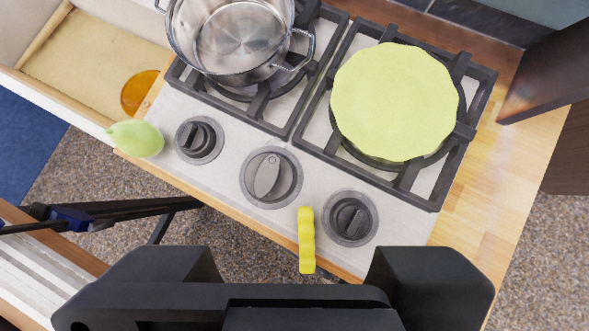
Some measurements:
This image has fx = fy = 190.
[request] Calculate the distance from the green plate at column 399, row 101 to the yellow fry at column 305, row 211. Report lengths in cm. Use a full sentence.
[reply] A straight line from the green plate at column 399, row 101 to the yellow fry at column 305, row 211 would be 11.8 centimeters long.
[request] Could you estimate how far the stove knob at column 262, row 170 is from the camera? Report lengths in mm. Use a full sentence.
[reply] The z-distance from the camera to the stove knob at column 262, row 170 is 156 millimeters.
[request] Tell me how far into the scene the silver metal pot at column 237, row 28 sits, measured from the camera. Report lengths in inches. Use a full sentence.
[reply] The camera is separated from the silver metal pot at column 237, row 28 by 6.8 inches.
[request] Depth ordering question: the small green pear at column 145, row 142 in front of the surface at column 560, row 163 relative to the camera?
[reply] yes
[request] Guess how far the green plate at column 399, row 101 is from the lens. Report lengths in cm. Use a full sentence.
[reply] Seen from the camera, the green plate at column 399, row 101 lies at a depth of 15.5 centimeters.
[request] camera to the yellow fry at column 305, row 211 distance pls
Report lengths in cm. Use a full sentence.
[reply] The distance between the lens and the yellow fry at column 305, row 211 is 16.0 centimeters.
